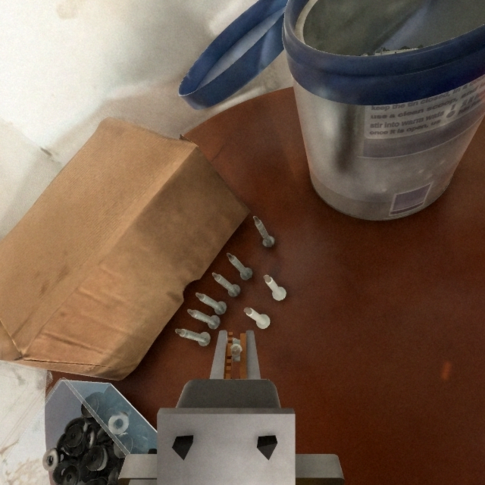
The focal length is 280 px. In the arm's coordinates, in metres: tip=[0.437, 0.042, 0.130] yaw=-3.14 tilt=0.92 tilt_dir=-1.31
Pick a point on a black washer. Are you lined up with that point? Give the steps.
Black washer: at (79, 433)
Where the gripper would land if lowered straight down: (277, 356)
Gap right in the image: about -0.166 m
Gap up in the image: about -0.059 m
Image right, in the arm's axes = (cos(yaw), sin(yaw)) = (cos(-3.14), sin(-3.14)) = (-1.000, -0.002)
Image up, in the arm's axes = (-sin(yaw), cos(yaw)) = (0.002, -1.000)
Move = gap right * image right + gap up * image up = -0.166 * (-1.000, -0.002) + (-0.059) * (0.002, -1.000) = (0.166, 0.059) m
Target = tip + move = (0.437, 0.042) + (0.166, 0.059) = (0.603, 0.101) m
Length of the move = sqrt(0.166^2 + 0.059^2) = 0.176 m
Lined up (within 0.02 m)? 0.176 >= 0.02, so no
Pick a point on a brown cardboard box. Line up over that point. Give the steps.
Brown cardboard box: at (101, 245)
Where the gripper would land if lowered straight down: (277, 356)
Gap right in the image: about -0.114 m
Gap up in the image: about 0.076 m
Image right, in the arm's axes = (cos(yaw), sin(yaw)) = (cos(-3.14), sin(-3.14)) = (-1.000, -0.002)
Image up, in the arm's axes = (-sin(yaw), cos(yaw)) = (0.002, -1.000)
Move = gap right * image right + gap up * image up = -0.114 * (-1.000, -0.002) + 0.076 * (0.002, -1.000) = (0.114, -0.076) m
Target = tip + move = (0.437, 0.042) + (0.114, -0.076) = (0.551, -0.034) m
Length of the move = sqrt(0.114^2 + (-0.076)^2) = 0.137 m
Lined up before moving (within 0.02 m)? 0.137 >= 0.02, so no
